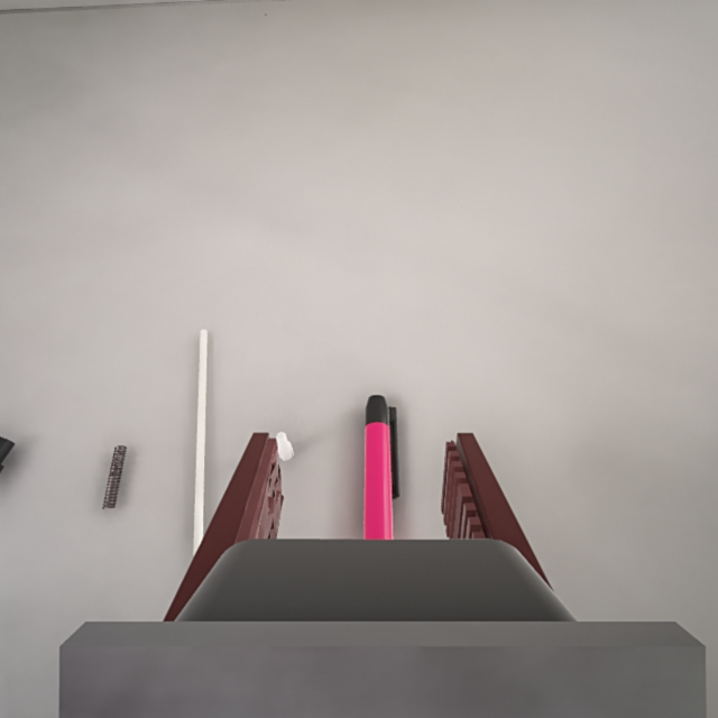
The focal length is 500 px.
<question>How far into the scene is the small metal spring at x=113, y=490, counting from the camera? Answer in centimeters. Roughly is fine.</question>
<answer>18</answer>
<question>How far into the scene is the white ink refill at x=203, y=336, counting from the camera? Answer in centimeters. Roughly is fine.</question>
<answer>22</answer>
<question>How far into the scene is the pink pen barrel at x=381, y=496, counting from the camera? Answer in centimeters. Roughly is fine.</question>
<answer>17</answer>
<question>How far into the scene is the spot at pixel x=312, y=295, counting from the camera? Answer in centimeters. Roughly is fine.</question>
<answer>24</answer>
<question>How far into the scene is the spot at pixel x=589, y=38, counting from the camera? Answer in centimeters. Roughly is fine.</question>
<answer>39</answer>
